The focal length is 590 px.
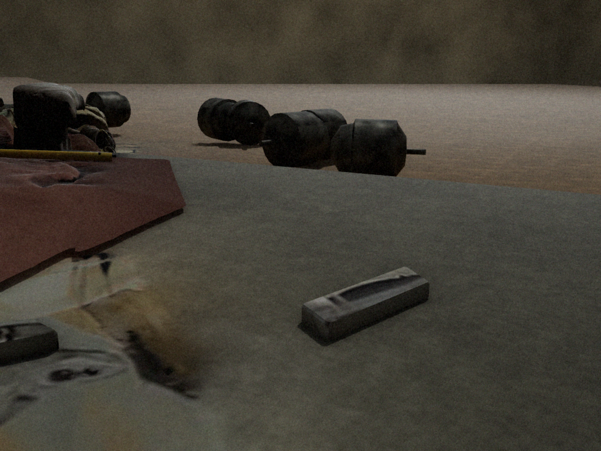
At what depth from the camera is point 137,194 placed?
55.3 cm

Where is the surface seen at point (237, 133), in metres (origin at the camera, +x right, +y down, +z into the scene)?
(-0.147, -0.218, 1.399)

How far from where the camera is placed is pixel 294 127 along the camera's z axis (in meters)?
1.07

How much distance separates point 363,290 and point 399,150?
2.115 feet

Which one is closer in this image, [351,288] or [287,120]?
[351,288]

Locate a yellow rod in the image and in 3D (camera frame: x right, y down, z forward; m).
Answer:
[94, 157], at (-0.250, -0.083, 0.721)

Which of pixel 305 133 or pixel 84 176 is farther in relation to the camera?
pixel 305 133

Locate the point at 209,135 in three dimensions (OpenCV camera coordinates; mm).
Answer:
(-230, -227, 1503)

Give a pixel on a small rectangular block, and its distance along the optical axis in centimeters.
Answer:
(349, 308), 33.1 centimeters

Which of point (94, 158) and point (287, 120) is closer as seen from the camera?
point (94, 158)

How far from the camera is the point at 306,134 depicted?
1.08 metres

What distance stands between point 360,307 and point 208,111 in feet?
3.94

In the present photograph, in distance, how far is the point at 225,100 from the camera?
1.46 metres

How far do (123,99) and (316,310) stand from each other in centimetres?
154.2

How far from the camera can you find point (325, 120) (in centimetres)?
115.7

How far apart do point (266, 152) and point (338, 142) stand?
0.19 metres

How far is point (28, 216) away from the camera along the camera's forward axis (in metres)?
0.45

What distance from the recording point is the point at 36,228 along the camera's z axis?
0.43m

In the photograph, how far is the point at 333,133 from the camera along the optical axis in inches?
45.80
